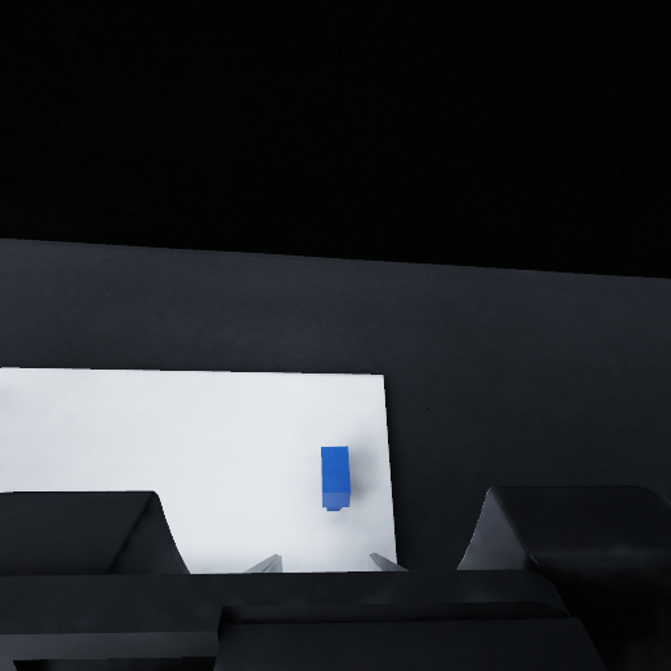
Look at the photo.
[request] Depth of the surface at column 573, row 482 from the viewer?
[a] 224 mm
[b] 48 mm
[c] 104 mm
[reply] [a] 224 mm
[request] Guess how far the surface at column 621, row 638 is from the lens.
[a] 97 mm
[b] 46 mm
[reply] [b] 46 mm
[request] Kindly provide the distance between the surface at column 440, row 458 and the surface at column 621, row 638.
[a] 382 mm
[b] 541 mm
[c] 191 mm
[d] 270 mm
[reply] [c] 191 mm
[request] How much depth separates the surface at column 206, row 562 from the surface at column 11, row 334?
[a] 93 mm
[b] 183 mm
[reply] [a] 93 mm
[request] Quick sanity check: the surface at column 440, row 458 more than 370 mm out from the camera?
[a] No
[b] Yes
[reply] [a] No
